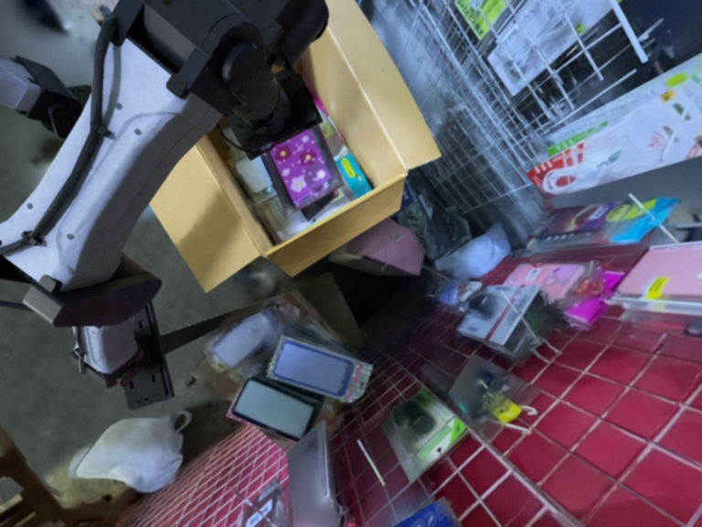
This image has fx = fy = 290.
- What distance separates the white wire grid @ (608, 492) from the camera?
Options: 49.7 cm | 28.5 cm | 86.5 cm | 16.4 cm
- 28.5 cm
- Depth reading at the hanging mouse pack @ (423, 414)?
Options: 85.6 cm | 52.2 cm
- 52.2 cm
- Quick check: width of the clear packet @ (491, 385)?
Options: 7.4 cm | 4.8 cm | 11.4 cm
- 11.4 cm
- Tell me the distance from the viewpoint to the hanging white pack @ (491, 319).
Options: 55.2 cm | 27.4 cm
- 55.2 cm
